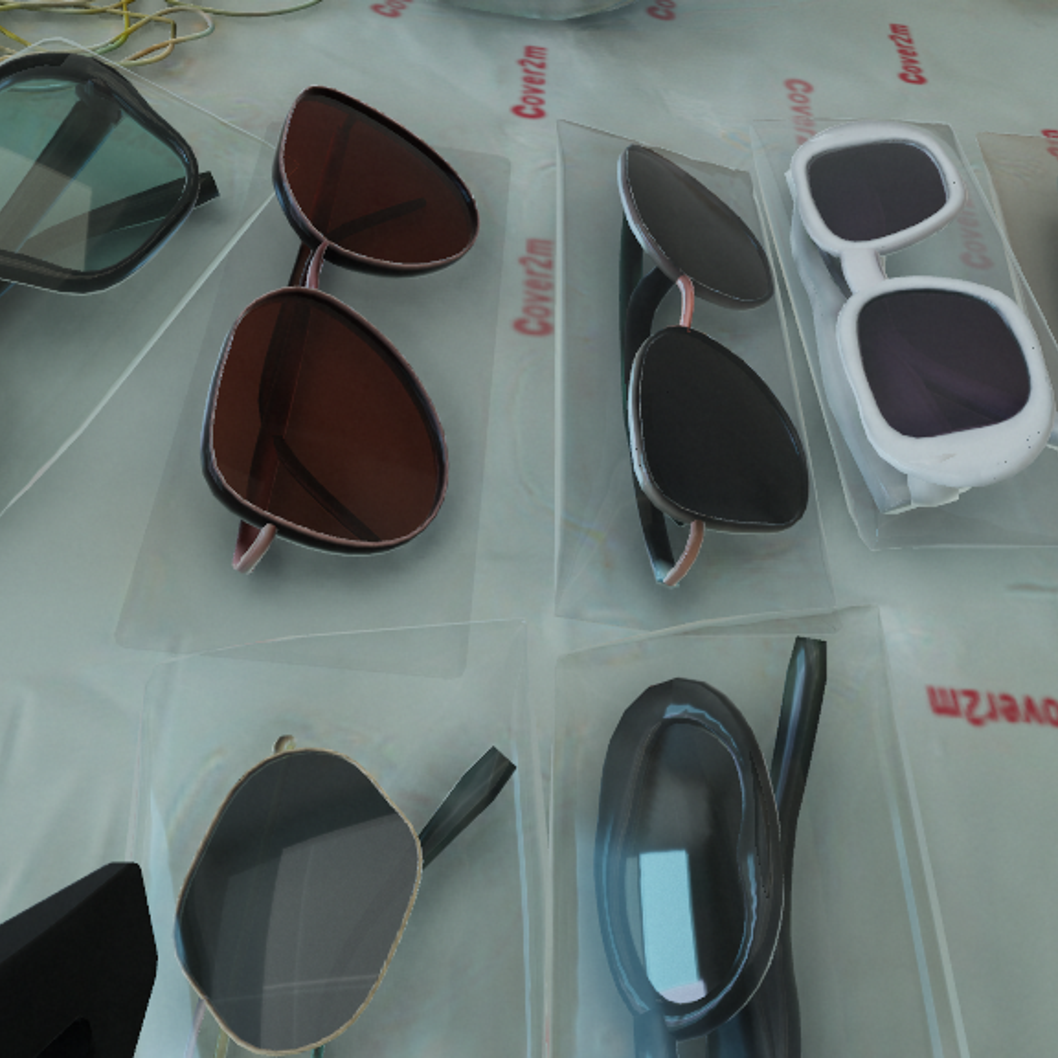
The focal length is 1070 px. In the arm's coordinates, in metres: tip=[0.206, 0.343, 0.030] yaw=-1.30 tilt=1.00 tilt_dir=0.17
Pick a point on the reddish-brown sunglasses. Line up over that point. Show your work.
Reddish-brown sunglasses: pixel (313, 474)
Spot straight below the gripper: (534, 1032)
Offset right in the image ≈ -0.049 m
Offset up in the image ≈ 0.107 m
Image right, in the arm's axes = (cos(yaw), sin(yaw)) = (cos(-1.30), sin(-1.30)) = (0.267, -0.964)
Image up, in the arm's axes = (-sin(yaw), cos(yaw)) = (0.964, 0.267)
Move = offset right × image right + offset up × image up = -0.049 × (0.267, -0.964) + 0.107 × (0.964, 0.267) = (0.090, 0.076) m
Goal = tip + move = (0.206, 0.343) + (0.090, 0.076) = (0.296, 0.419) m
Distance to move = √(0.090² + 0.076²) = 0.118 m
Already lined up (within 0.02 m)? 0.118 ≥ 0.02, so no
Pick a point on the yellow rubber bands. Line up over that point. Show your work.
Yellow rubber bands: pixel (116, 41)
Spot straight below the gripper: (534, 1032)
Offset right in the image ≈ -0.130 m
Offset up in the image ≈ 0.274 m
Image right, in the arm's axes = (cos(yaw), sin(yaw)) = (cos(-1.30), sin(-1.30)) = (0.267, -0.964)
Image up, in the arm's axes = (-sin(yaw), cos(yaw)) = (0.964, 0.267)
Move = offset right × image right + offset up × image up = -0.130 × (0.267, -0.964) + 0.274 × (0.964, 0.267) = (0.229, 0.198) m
Goal = tip + move = (0.206, 0.343) + (0.229, 0.198) = (0.435, 0.541) m
Distance to move = √(0.229² + 0.198²) = 0.303 m
Already lined up (within 0.02 m)? 0.303 ≥ 0.02, so no
